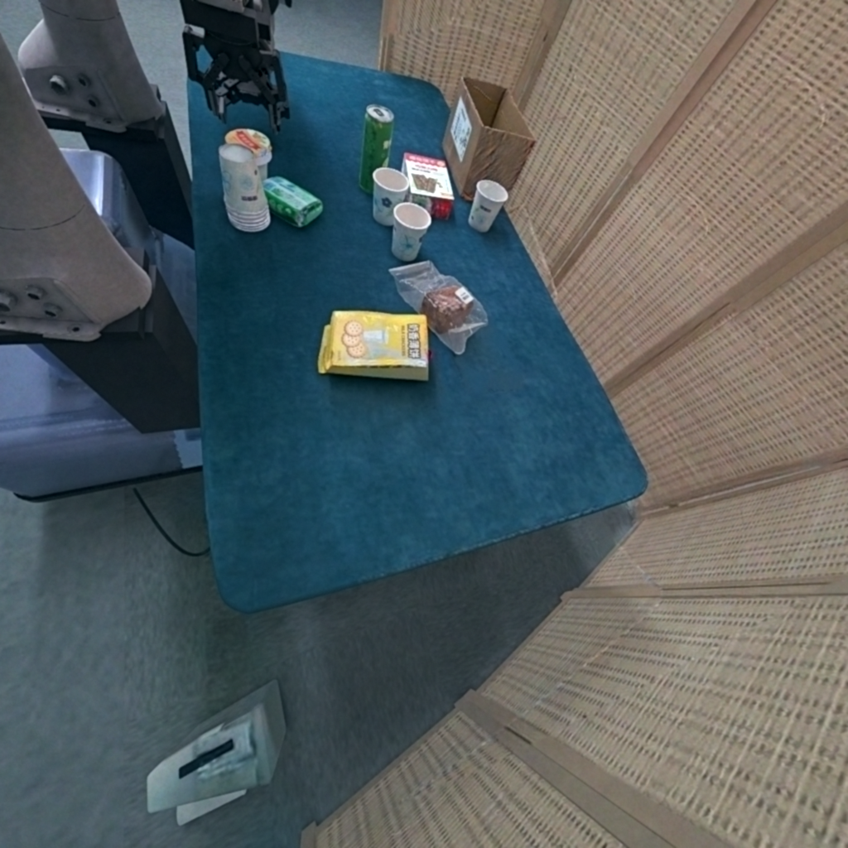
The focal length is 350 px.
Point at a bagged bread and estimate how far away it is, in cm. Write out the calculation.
Position in the image: (458, 314)
Edges: (408, 265), (472, 333)
Size in pixels = √((472 - 408)² + (333 - 265)²) = 93 px
Actual size ≈ 17.7 cm
Depth = focal length · actual size / size in pixels = 350 · 17.7 / 93 = 66.6 cm
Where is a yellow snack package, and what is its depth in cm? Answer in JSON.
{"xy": [365, 351], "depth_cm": 55.0}
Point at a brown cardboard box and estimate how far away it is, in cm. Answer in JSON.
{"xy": [496, 126], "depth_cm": 92.5}
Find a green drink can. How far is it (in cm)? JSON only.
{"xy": [378, 148], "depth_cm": 72.1}
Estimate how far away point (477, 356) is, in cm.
67.1
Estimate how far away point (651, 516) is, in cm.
140.4
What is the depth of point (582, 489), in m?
0.60
